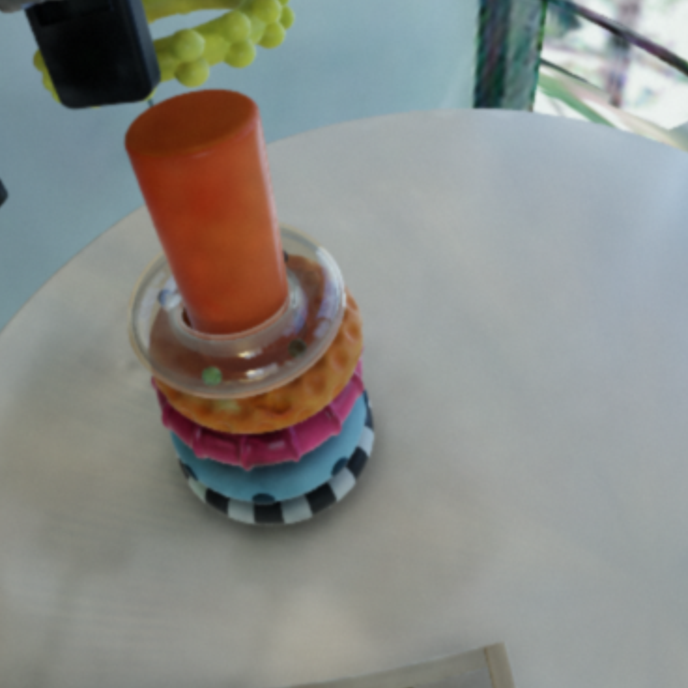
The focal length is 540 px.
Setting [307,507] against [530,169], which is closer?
[307,507]

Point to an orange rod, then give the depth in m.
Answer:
(189, 165), 0.129 m

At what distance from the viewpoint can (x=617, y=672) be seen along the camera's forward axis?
0.207 m

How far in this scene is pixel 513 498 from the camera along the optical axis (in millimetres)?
266

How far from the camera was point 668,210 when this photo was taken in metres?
0.412

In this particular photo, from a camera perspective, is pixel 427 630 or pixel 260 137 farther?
pixel 427 630

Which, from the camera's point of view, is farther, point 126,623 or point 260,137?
point 126,623

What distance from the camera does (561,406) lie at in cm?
29.9

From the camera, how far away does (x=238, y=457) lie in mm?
206

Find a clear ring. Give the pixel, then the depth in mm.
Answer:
(311, 281), 188 mm

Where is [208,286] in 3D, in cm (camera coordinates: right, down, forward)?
(-4.2, -1.8, 16.5)

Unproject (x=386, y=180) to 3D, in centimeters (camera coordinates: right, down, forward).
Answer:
(3.7, -13.5, 43.1)

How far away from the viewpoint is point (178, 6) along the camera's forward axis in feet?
0.425

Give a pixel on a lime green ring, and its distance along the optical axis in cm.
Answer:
(191, 57), 9.7 cm

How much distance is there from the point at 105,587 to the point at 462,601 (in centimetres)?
18.0

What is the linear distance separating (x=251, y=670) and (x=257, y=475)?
0.096 metres

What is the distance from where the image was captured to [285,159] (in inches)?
17.94

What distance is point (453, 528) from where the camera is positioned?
0.258 meters

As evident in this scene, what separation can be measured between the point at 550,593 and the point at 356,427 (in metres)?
0.130

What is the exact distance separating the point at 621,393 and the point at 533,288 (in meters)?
0.094
